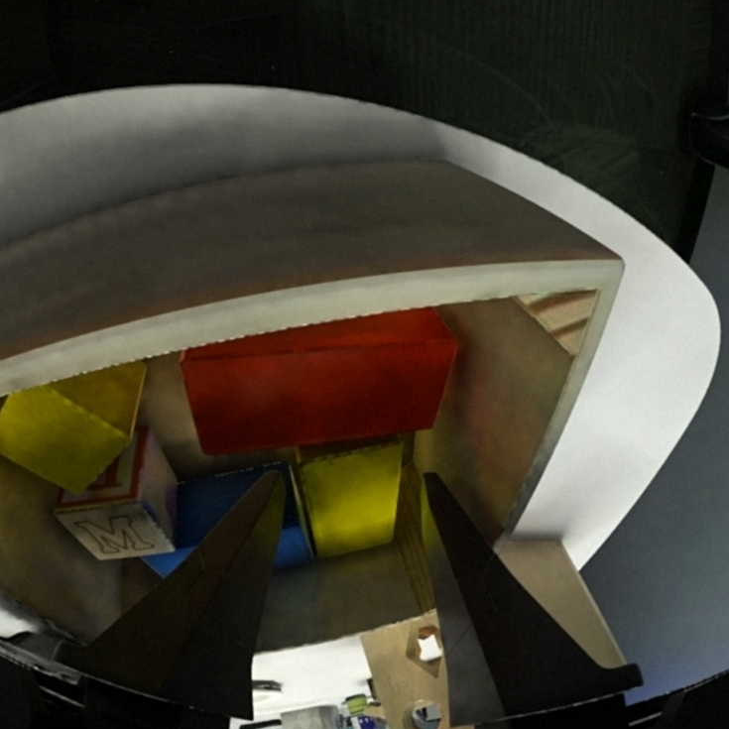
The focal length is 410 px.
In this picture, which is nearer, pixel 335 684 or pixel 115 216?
pixel 115 216

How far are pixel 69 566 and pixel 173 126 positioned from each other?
0.121 metres

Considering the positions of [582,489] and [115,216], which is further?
[582,489]

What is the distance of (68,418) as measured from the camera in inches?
2.80

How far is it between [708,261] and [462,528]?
1508 mm

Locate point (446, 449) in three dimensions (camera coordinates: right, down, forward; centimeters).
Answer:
(2.5, 2.6, 11.9)

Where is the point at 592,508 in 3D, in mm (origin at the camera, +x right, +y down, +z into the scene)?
(188, 117, 285)

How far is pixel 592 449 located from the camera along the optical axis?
214 mm

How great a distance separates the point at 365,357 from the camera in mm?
84

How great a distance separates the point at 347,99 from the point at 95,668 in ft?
0.410

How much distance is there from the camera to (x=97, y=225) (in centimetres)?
6.6

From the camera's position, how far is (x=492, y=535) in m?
0.094

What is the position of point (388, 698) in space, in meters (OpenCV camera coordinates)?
(0.015, 0.250, 0.233)

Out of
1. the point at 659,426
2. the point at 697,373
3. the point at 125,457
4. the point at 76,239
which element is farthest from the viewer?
the point at 659,426

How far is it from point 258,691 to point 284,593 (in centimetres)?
42.9

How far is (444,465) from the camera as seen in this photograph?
123 millimetres

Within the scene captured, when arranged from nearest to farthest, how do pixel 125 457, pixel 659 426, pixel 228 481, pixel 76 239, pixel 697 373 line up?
1. pixel 76 239
2. pixel 125 457
3. pixel 228 481
4. pixel 697 373
5. pixel 659 426

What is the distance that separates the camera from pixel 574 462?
217mm

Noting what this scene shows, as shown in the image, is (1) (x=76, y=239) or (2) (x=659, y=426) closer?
(1) (x=76, y=239)

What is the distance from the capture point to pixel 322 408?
0.090 metres

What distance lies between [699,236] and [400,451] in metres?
1.517

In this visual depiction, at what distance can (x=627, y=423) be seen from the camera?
20.8cm

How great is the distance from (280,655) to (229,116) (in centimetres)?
43.0
